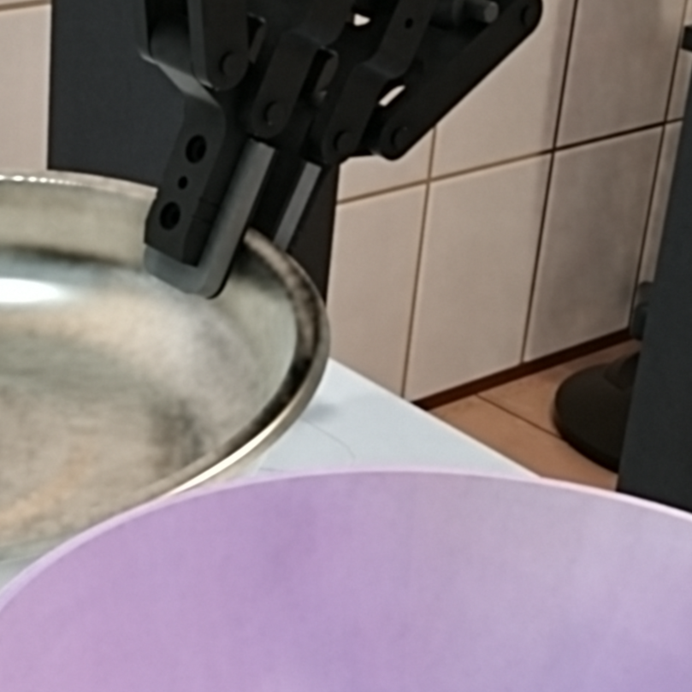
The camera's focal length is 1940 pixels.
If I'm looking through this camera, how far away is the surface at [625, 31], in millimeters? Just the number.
2229
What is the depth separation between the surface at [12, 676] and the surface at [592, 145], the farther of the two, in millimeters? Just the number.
1999
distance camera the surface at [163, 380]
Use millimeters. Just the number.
440
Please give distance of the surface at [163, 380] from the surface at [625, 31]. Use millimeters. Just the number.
1860
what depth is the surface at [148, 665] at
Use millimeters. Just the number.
297
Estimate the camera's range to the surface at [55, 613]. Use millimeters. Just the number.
279
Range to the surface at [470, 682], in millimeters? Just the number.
320
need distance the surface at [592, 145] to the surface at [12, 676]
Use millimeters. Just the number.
2045
